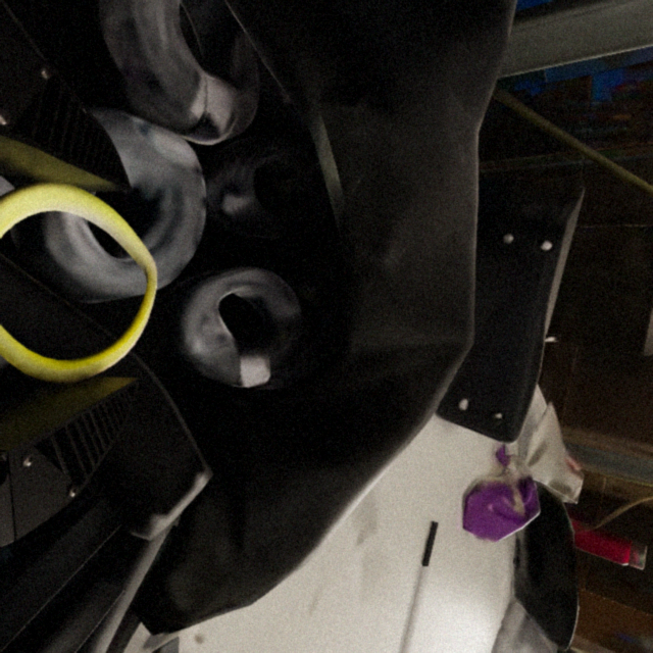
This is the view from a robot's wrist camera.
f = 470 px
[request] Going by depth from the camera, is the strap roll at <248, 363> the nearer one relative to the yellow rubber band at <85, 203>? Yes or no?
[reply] No.
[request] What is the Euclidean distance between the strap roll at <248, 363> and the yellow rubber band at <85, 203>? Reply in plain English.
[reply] Close to 184mm.
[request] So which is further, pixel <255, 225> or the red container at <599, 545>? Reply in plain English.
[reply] Farther: the red container at <599, 545>
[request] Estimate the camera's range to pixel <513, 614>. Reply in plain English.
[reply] Roughly 1014mm from the viewpoint.
